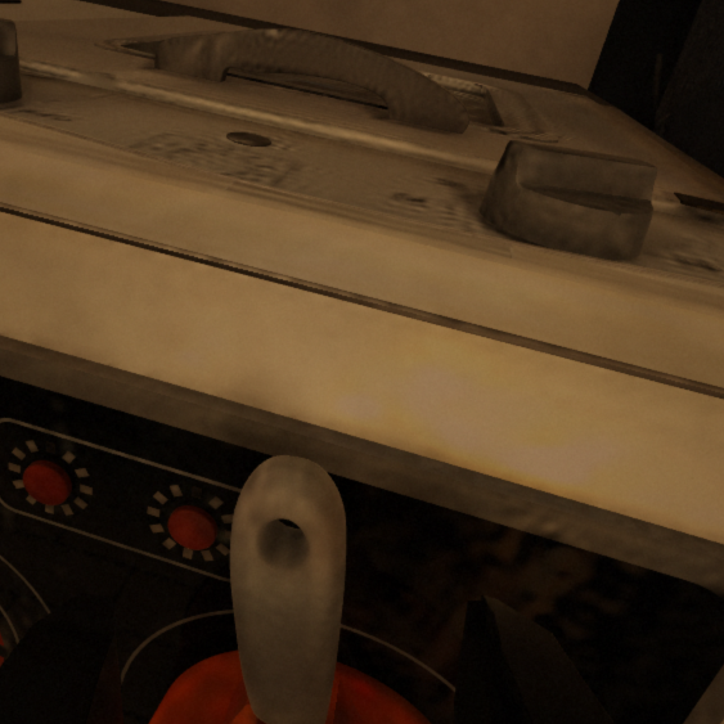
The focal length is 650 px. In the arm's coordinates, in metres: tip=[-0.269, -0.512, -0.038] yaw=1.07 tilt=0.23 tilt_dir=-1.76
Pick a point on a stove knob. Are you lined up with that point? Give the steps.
Stove knob: pixel (590, 219)
Going straight down, the gripper lands at: (296, 618)
Gap right in the image ~ 0.053 m
Gap up in the image ~ 0.047 m
Image right, in the arm's axes = (cos(yaw), sin(yaw)) = (cos(1.07), sin(1.07)) = (0.480, 0.877)
Image up, in the arm's axes = (-sin(yaw), cos(yaw)) = (-0.877, 0.480)
Move = gap right * image right + gap up * image up = 0.053 * (0.480, 0.877) + 0.047 * (-0.877, 0.480) = (-0.016, 0.069) m
Goal = tip + move = (-0.269, -0.512) + (-0.016, 0.069) = (-0.285, -0.443) m
Length of the move = sqrt((-0.016)**2 + 0.069**2) = 0.071 m
Lined up (within 0.02 m)? 0.071 >= 0.02, so no
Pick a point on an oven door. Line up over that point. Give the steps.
Oven door: pixel (253, 68)
Going straight down, the gripper lands at: (296, 618)
Gap right in the image ~ -0.059 m
Gap up in the image ~ 0.070 m
Image right, in the arm's axes = (cos(yaw), sin(yaw)) = (cos(1.07), sin(1.07)) = (0.480, 0.877)
Image up, in the arm's axes = (-sin(yaw), cos(yaw)) = (-0.877, 0.480)
Move = gap right * image right + gap up * image up = -0.059 * (0.480, 0.877) + 0.070 * (-0.877, 0.480) = (-0.090, -0.018) m
Goal = tip + move = (-0.269, -0.512) + (-0.090, -0.018) = (-0.359, -0.530) m
Length of the move = sqrt((-0.090)**2 + (-0.018)**2) = 0.092 m
Lined up before the move (within 0.02 m)? 0.092 >= 0.02, so no
